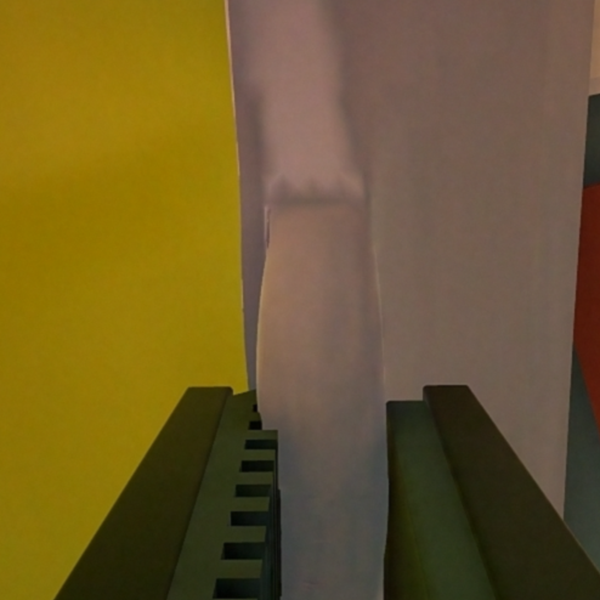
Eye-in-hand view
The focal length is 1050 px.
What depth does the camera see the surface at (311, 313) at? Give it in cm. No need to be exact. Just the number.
7
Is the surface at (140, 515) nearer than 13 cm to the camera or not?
yes
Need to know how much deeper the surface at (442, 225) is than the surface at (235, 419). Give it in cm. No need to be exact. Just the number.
4
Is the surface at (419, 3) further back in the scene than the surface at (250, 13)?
yes
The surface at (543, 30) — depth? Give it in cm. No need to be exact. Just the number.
14
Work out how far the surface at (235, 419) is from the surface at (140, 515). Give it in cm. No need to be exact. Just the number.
2
